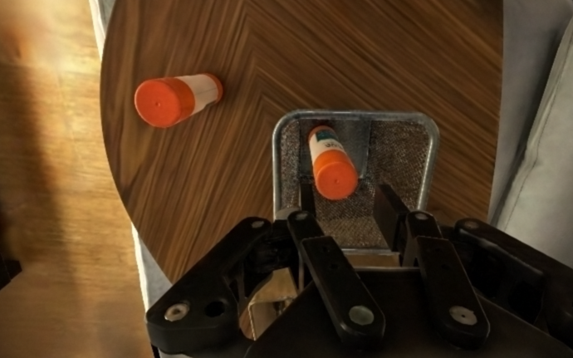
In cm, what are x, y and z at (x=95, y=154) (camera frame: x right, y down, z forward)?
(-84.2, -10.9, 129.8)

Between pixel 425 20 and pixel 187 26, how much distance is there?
0.202 m

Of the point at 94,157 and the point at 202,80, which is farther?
the point at 94,157

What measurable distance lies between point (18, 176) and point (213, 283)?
1732mm

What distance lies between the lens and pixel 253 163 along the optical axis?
292 mm

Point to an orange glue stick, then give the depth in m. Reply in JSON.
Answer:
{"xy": [209, 94], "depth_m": 0.226}

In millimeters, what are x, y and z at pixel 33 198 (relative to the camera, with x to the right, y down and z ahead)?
(-1186, 91, 1384)

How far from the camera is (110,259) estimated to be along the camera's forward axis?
152.4 centimetres

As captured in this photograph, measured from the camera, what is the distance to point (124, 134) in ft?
0.933

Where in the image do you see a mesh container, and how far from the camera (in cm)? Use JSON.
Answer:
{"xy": [355, 136], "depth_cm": 27.6}

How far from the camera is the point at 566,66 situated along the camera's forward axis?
472 millimetres

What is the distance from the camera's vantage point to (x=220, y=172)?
0.297 m

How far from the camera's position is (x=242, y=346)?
75 millimetres

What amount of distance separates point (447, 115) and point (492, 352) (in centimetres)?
25.1

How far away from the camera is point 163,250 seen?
0.335 metres

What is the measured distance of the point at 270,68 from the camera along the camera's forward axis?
25.8 centimetres

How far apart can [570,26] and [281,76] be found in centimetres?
53.5

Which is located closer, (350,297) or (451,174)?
(350,297)
